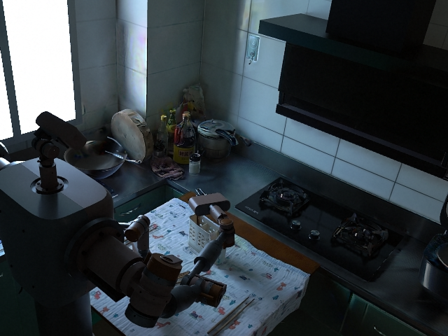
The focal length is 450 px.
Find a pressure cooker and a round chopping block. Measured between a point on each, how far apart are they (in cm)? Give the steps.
Pressure cooker: at (211, 138), depth ≈ 260.8 cm
Round chopping block: at (136, 136), depth ≈ 242.2 cm
Gap across the image ≈ 39.9 cm
Depth gap = 260.8 − 242.2 = 18.6 cm
Straight-line distance = √(gap across the image² + depth gap²) = √(39.9² + 18.6²) = 44.0 cm
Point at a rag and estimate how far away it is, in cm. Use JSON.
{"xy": [160, 169], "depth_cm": 249.7}
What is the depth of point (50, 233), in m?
1.026
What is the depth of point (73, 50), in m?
2.320
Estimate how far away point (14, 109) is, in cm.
219.2
